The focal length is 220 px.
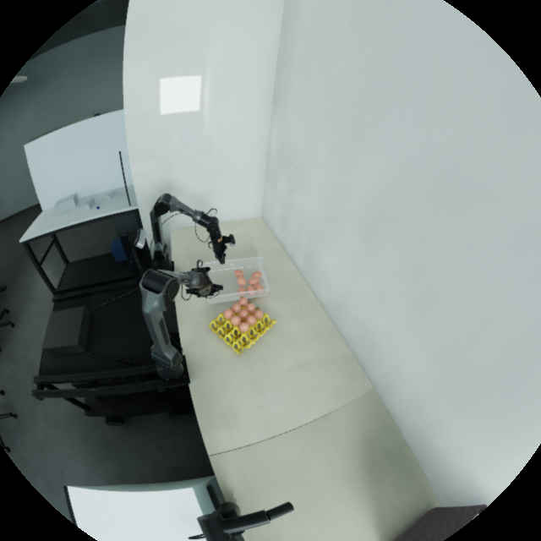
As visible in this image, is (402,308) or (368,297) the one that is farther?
(368,297)

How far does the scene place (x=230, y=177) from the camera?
4.525 feet

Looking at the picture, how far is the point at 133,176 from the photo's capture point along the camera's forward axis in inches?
43.15

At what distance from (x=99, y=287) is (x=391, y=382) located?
1.494 metres

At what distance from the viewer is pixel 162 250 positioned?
101.4 centimetres

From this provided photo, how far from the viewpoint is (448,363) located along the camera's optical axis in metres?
0.448

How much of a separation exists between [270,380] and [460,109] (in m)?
1.050

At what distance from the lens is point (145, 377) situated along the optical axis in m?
0.914

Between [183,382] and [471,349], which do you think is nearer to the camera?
[471,349]

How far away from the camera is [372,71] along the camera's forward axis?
0.451 meters

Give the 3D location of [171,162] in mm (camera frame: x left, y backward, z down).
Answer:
(608, -1151, -660)

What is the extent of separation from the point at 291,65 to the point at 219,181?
2.844 ft

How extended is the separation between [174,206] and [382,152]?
2.718 ft

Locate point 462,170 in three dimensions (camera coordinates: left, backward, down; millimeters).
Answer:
(-448, -339, -233)

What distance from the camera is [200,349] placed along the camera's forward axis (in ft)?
2.802

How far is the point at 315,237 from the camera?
1.033m

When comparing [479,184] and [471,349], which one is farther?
[471,349]

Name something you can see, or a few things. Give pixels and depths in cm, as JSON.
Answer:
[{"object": "yellow tray", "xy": [248, 339], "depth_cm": 88.1}, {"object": "grey box", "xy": [64, 328], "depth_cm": 71.5}]
